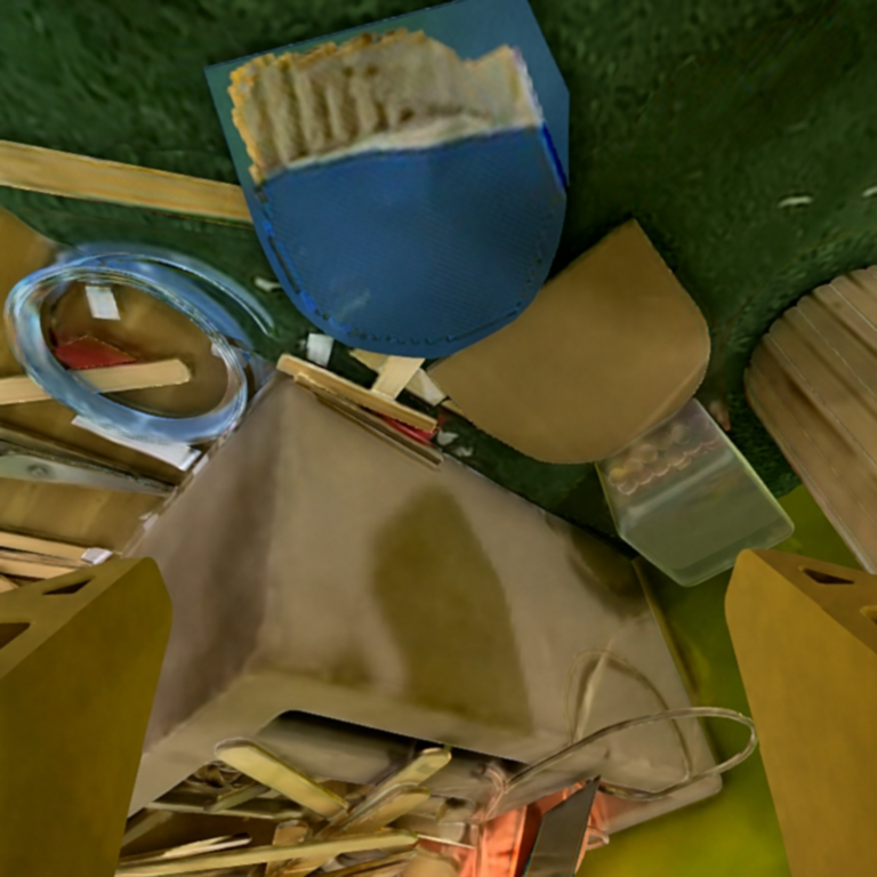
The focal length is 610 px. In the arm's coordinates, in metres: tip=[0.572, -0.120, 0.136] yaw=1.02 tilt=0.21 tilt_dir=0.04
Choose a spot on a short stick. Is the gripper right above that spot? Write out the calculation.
Short stick: at (337, 386)
Where the gripper would land: (406, 289)
Gap right in the picture ≈ -0.022 m
Gap up in the picture ≈ -0.030 m
Picture right, in the arm's axes = (cos(yaw), sin(yaw)) = (cos(1.02), sin(1.02)) = (0.523, 0.852)
Picture up, in the arm's axes = (-sin(yaw), cos(yaw)) = (-0.852, 0.523)
Move = gap right * picture right + gap up * picture up = -0.022 * (0.523, 0.852) + (-0.030) * (-0.852, 0.523) = (0.014, -0.034) m
Goal = tip + move = (0.572, -0.120) + (0.014, -0.034) = (0.586, -0.154) m
Length of the move = sqrt(0.014^2 + (-0.034)^2) = 0.037 m
Lined up (within 0.02 m)? 0.037 >= 0.02, so no
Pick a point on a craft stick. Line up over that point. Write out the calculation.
Craft stick: at (27, 160)
Where the gripper would land: (406, 289)
Gap right in the picture ≈ -0.081 m
Gap up in the picture ≈ 0.036 m
Picture right, in the arm's axes = (cos(yaw), sin(yaw)) = (cos(1.02), sin(1.02)) = (0.523, 0.852)
Picture up, in the arm's axes = (-sin(yaw), cos(yaw)) = (-0.852, 0.523)
Move = gap right * picture right + gap up * picture up = -0.081 * (0.523, 0.852) + 0.036 * (-0.852, 0.523) = (-0.073, -0.050) m
Goal = tip + move = (0.572, -0.120) + (-0.073, -0.050) = (0.499, -0.170) m
Length of the move = sqrt((-0.073)^2 + (-0.050)^2) = 0.088 m
Already lined up (within 0.02 m)? 0.088 >= 0.02, so no
